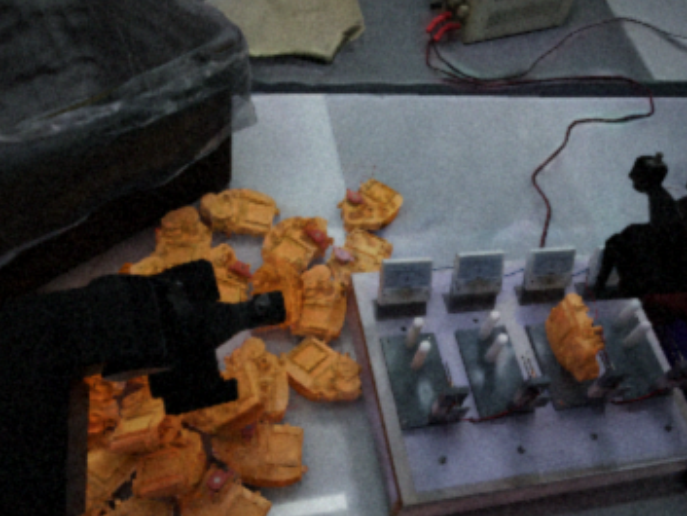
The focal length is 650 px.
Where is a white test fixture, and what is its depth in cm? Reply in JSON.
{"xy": [407, 368], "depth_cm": 77.8}
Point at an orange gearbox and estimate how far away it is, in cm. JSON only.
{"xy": [324, 380], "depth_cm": 80.6}
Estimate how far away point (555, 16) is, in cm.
134.0
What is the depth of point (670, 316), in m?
0.942
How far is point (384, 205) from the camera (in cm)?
98.4
